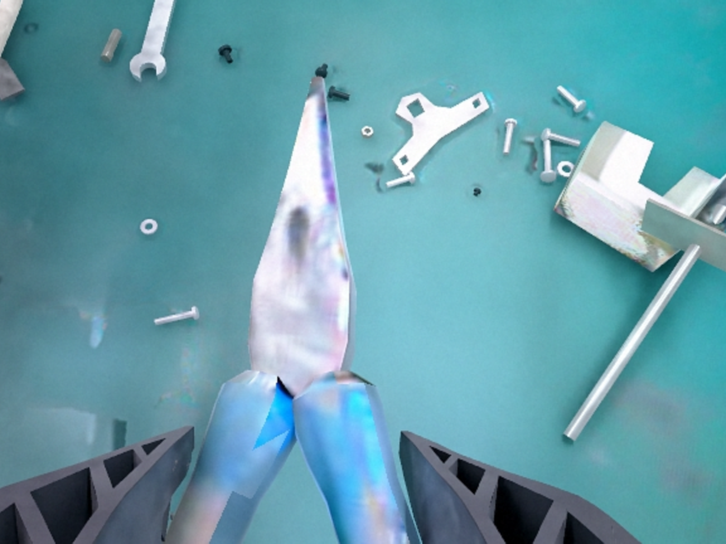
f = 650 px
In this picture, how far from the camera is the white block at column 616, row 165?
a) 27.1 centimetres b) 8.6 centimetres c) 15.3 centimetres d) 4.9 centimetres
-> a) 27.1 centimetres
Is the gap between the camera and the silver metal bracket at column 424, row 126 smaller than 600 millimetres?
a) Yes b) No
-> a) Yes
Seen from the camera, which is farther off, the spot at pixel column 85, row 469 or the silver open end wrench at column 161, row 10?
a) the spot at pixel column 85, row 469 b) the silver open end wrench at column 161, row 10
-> b) the silver open end wrench at column 161, row 10
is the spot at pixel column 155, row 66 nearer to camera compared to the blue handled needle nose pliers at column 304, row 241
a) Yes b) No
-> b) No
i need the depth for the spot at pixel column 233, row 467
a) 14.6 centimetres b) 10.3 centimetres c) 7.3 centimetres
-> b) 10.3 centimetres
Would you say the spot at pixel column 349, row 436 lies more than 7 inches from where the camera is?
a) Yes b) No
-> b) No
